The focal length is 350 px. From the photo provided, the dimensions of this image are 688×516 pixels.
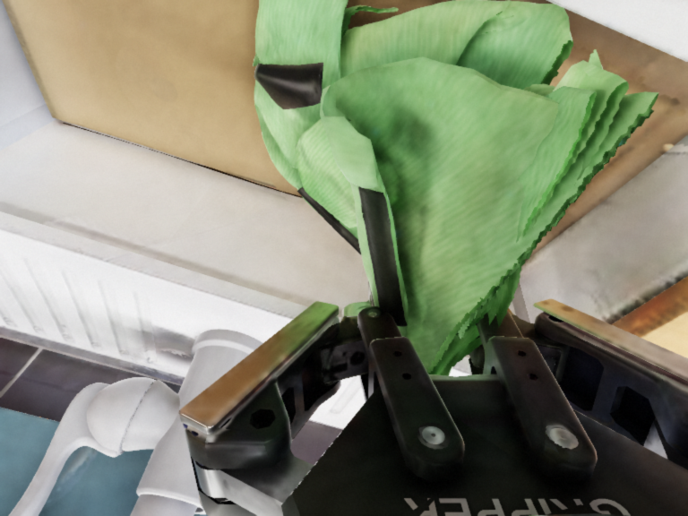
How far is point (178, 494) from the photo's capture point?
0.145 m

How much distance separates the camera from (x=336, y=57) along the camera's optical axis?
0.139 meters

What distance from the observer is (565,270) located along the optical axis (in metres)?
0.204

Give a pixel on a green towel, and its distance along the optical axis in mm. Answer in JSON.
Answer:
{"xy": [408, 98], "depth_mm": 112}

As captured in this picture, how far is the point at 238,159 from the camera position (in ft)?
0.757

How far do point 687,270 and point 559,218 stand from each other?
96mm

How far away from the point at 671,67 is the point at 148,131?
272 millimetres

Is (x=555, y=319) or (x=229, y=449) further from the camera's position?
(x=555, y=319)

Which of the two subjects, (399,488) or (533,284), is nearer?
(399,488)

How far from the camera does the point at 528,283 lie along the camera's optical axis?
0.233m

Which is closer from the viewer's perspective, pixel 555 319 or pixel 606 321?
pixel 555 319

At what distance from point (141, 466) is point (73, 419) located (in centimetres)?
5.2

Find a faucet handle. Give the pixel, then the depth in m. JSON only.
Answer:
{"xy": [99, 425], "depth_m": 0.156}

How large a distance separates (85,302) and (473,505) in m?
0.214

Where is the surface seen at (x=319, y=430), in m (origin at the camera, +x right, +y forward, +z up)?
(-0.018, 0.260, -0.127)

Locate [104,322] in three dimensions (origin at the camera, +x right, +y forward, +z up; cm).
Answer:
(-14.2, 21.0, -3.9)

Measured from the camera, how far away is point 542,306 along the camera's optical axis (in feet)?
0.388

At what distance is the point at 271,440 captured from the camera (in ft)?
0.248

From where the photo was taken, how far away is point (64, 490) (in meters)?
0.173
